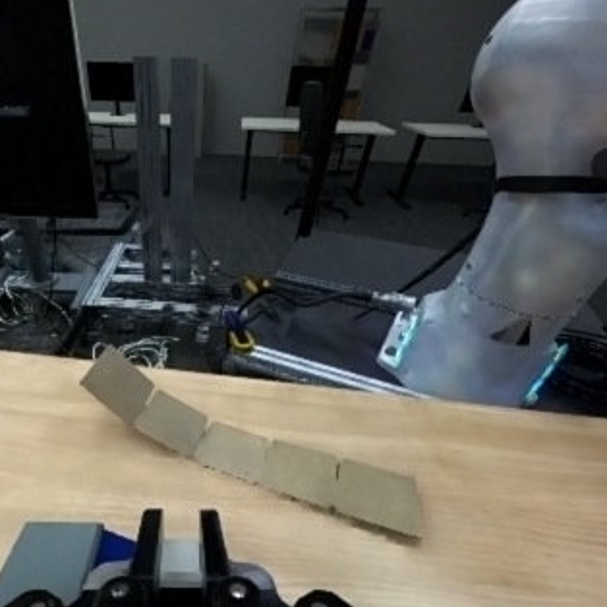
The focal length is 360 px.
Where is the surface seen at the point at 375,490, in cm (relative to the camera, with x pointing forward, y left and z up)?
(25.5, -4.1, -13.3)

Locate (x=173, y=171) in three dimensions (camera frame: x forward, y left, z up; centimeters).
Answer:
(153.7, 59.5, 53.1)

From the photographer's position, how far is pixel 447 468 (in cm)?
30.0

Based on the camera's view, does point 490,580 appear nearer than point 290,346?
Yes

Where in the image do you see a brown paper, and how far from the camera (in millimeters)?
(304, 476), 251 millimeters

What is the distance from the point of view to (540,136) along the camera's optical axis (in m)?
0.408

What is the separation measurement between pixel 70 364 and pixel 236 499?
20.0 cm

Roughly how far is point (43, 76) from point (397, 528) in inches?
44.52

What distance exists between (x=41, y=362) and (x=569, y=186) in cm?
48.8

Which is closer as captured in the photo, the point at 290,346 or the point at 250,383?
the point at 250,383

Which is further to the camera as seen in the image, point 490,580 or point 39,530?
point 490,580

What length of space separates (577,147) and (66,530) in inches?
18.14

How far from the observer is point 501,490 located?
297 millimetres

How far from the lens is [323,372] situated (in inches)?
19.73

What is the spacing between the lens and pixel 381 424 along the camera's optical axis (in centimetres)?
32.3

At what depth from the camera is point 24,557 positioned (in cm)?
8.9

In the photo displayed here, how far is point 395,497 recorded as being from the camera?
0.831ft

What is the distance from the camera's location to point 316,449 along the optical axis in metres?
0.280
